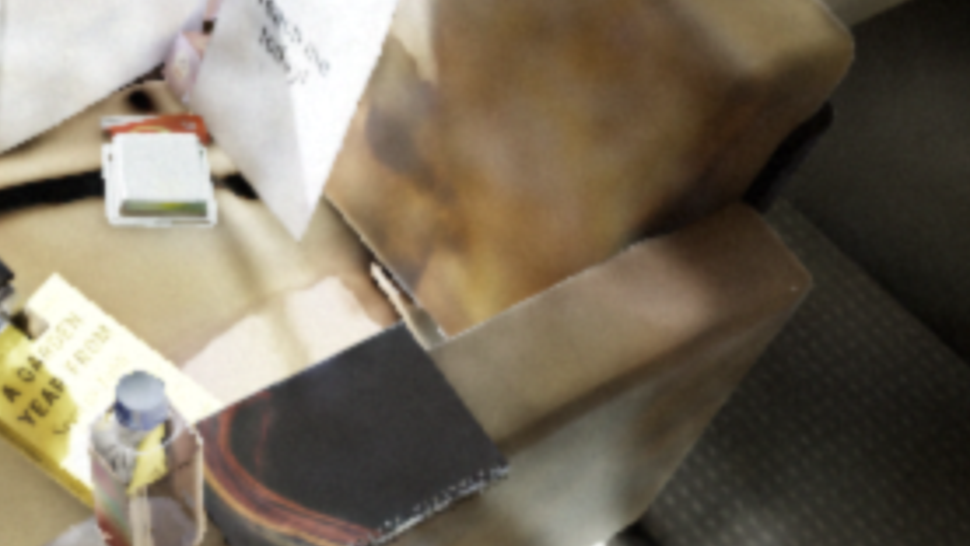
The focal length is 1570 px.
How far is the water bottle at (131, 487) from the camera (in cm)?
103.3
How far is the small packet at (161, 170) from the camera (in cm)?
155.5
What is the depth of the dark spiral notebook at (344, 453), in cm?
124.0
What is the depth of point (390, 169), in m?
1.51
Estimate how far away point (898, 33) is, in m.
2.67
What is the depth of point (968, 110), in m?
2.60
